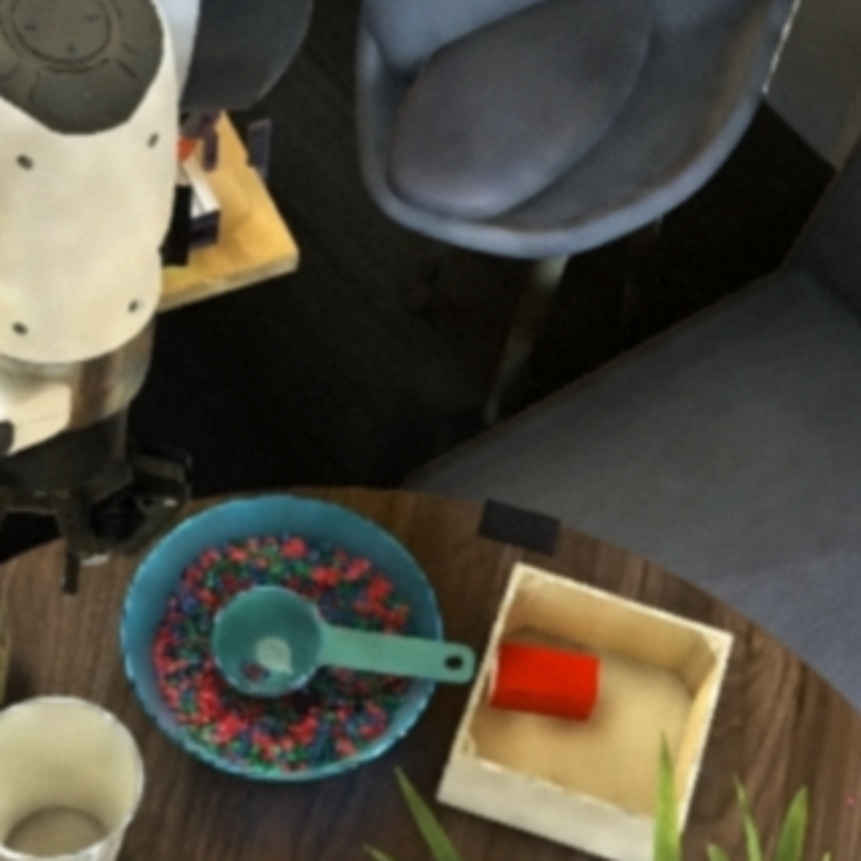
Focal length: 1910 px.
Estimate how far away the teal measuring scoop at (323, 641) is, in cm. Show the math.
Real span ≈ 12.7 cm
Endpoints: (210, 641), (441, 641)
Span in pixels = 441 - 210 = 231 px
Depth = focal length * real span / span in pixels = 1910 * 12.7 / 231 = 105.0 cm
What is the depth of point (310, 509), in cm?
108.9
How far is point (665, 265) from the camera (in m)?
2.692
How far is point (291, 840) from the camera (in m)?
1.054
